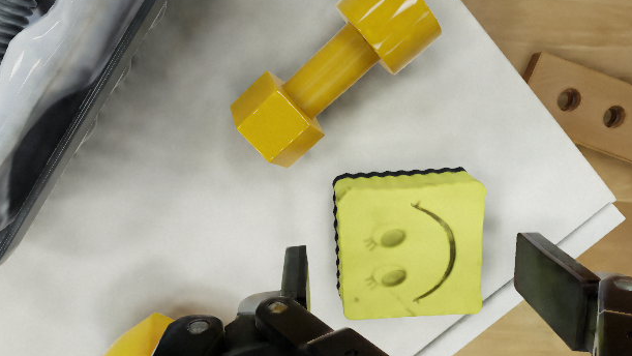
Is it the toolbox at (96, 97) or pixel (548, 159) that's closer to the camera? the toolbox at (96, 97)
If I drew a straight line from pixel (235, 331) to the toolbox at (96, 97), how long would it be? 7.0 centimeters
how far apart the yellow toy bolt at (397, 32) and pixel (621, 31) 21.6 centimeters
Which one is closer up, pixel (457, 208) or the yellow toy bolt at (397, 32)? the yellow toy bolt at (397, 32)
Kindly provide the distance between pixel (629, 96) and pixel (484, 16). 9.8 centimeters
